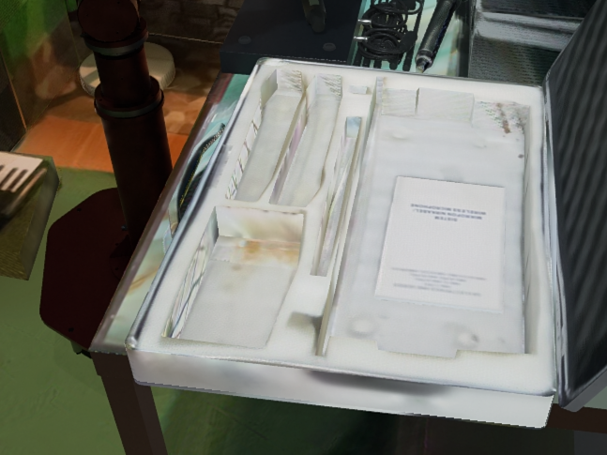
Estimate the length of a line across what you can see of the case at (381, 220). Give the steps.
True size: about 45.4 cm
Edge pixels: (195, 200), (544, 239)
Size in the image = sqrt((544 - 195)^2 + (239 - 200)^2) = 351 px
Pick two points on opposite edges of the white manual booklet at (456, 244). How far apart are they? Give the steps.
True size: about 15.8 cm
Edge pixels: (385, 237), (503, 250)
Size in the image = sqrt((503 - 385)^2 + (250 - 237)^2) = 119 px
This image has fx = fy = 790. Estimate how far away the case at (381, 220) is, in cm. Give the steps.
Depth = focal length * true size / size in the image = 790 * 45.4 / 351 = 102.2 cm
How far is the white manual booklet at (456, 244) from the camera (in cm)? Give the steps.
Depth = focal length * true size / size in the image = 790 * 15.8 / 119 = 104.9 cm
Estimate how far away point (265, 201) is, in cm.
104.4
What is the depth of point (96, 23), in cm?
148.1
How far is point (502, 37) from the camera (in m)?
1.288
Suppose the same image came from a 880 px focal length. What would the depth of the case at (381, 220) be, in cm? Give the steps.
Depth = focal length * true size / size in the image = 880 * 45.4 / 351 = 113.8 cm
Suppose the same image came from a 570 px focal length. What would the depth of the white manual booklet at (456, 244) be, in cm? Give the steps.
Depth = focal length * true size / size in the image = 570 * 15.8 / 119 = 75.7 cm
